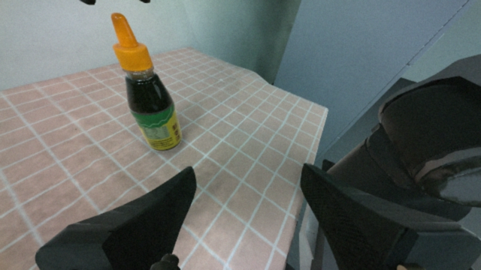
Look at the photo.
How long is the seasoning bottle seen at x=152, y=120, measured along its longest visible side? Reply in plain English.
Best guess, 5.0 in.
